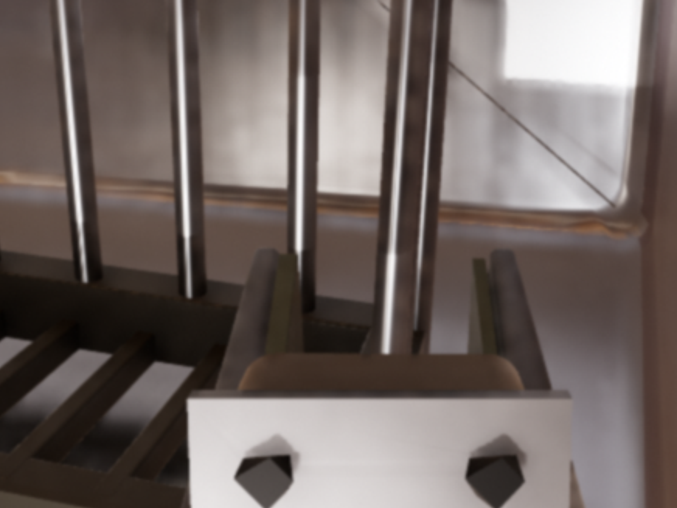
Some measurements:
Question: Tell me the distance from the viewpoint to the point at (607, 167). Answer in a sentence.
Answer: That's 37.2 centimeters.

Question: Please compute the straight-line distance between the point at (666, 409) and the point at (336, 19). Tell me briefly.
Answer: About 19.2 centimeters.

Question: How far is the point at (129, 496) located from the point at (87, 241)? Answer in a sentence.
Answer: It's about 8.5 centimeters.

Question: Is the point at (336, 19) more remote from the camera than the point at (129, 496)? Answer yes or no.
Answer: Yes.

